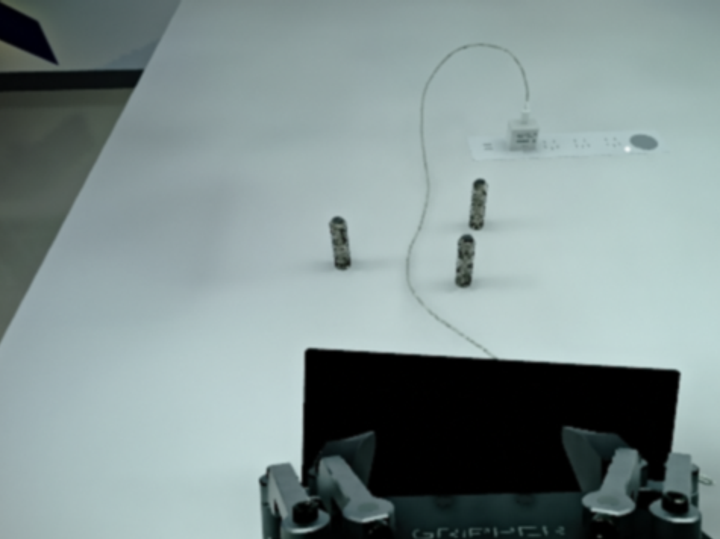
[request] Is the surface at 378,300 at a distance of less than 520 mm from the tips of the gripper fingers?
[reply] yes
[request] Estimate how far the surface at 302,259 sits to the left or right of the gripper tips. Answer in millimetres.
[reply] left by 154
[request] In the gripper's frame of reference, is the surface at 504,436 up or down from the jaws' axis, and how much (millimetres)?
[reply] down by 38
[request] How far in the gripper's pointing direction does the surface at 504,436 lie beyond the fingertips (millimetres)? Just the number.
[reply] 106
[request] The surface at 302,259 — depth (millimetres)? Just the number.
[reply] 565
[request] What side-to-side motion aligns the claw with the surface at 504,436 (millimetres)?
[reply] right by 27
[request] What is the up/down distance the TCP must travel in the tool frame to align with the surface at 302,259 (millimetres)?
[reply] up by 71
